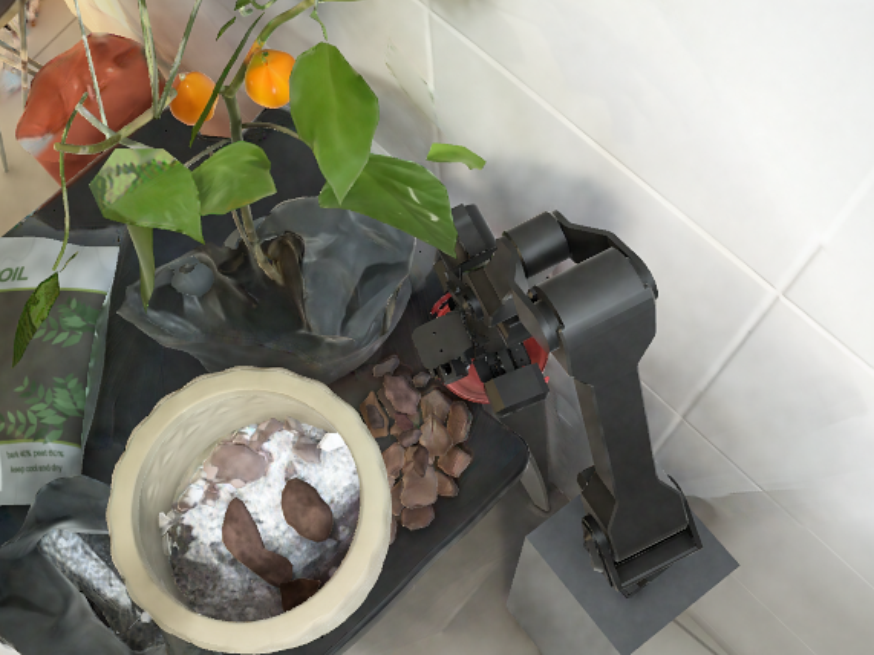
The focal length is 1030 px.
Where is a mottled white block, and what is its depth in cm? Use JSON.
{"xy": [95, 588], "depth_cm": 113.3}
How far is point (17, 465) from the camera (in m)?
1.227
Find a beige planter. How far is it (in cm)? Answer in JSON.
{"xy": [161, 476], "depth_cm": 106.5}
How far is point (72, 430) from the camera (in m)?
1.223
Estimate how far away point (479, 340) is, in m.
1.051
